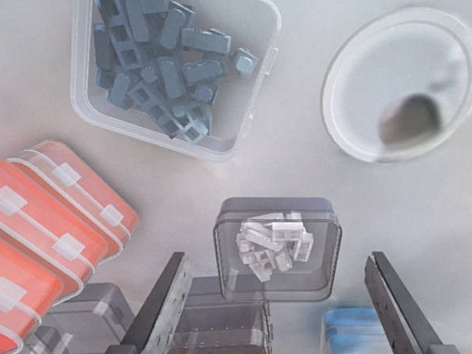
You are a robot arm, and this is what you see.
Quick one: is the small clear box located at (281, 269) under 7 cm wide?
yes

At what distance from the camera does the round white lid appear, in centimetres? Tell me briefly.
Close to 9.2 cm.

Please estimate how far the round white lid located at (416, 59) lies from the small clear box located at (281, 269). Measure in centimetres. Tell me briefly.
Roughly 10.4 cm.

